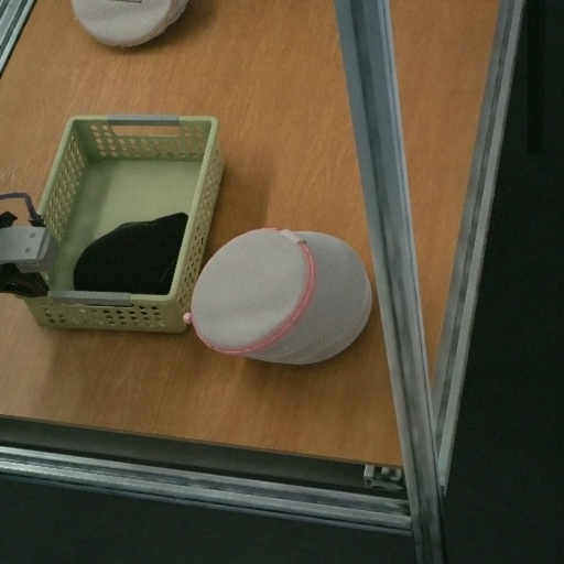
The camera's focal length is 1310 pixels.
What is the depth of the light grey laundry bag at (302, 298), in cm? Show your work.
Real size ≈ 20.6 cm
Edge pixels: (196, 283), (371, 308)
Size in the image = √((371 − 196)² + (308 − 283)²) = 177 px
Depth = focal length × real size / size in the image = 1310 × 20.6 / 177 = 152.5 cm
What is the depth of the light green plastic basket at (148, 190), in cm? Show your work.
Real size ≈ 21.4 cm
Edge pixels: (40, 200), (205, 240)
Size in the image = √((205 − 40)² + (240 − 200)²) = 170 px
Depth = focal length × real size / size in the image = 1310 × 21.4 / 170 = 164.9 cm
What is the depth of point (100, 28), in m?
1.901
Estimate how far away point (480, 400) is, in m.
2.359
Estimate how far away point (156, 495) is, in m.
1.541
